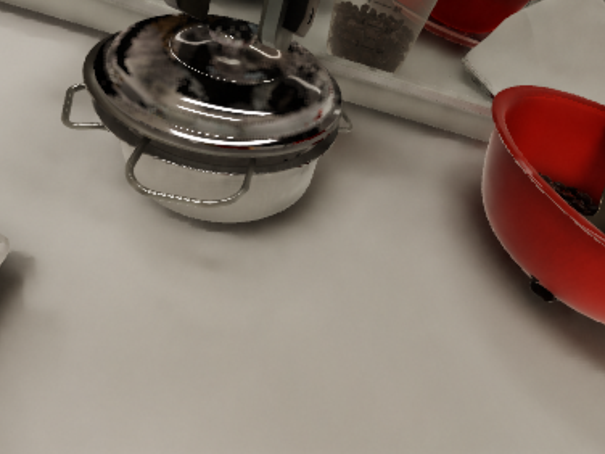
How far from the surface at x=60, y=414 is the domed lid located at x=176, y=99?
3.8 inches
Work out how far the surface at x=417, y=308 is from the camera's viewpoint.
5.2 inches
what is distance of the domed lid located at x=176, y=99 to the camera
4.1 inches
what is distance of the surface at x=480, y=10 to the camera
14.3 inches
